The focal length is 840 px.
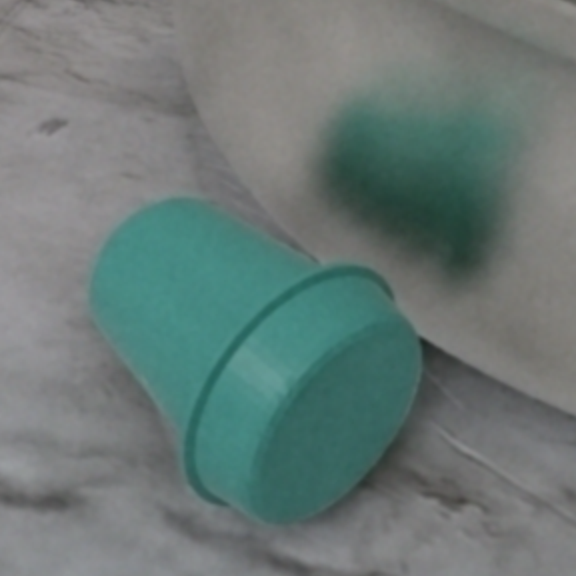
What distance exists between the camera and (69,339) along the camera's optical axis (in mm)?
136

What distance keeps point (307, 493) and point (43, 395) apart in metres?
0.044

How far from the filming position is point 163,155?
0.174 m

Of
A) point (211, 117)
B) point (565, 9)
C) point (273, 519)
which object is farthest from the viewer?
point (211, 117)

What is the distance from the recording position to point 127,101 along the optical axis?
0.186 meters

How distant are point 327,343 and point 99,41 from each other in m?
0.135

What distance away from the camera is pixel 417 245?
0.118 m

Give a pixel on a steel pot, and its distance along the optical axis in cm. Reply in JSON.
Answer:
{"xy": [537, 147], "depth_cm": 9.4}

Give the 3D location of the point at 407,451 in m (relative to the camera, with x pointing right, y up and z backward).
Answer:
(0.018, -0.024, -0.130)

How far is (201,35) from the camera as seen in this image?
0.460 feet

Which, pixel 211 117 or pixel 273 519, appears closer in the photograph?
pixel 273 519

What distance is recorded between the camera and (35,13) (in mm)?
208

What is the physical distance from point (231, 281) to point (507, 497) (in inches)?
2.16

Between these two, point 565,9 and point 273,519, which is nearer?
point 565,9

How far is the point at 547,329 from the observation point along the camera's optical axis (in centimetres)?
11.4

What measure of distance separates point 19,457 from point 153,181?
2.57 inches

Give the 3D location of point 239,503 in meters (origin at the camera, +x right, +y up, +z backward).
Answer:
(-0.006, -0.025, -0.103)

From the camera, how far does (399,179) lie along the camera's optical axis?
112 mm
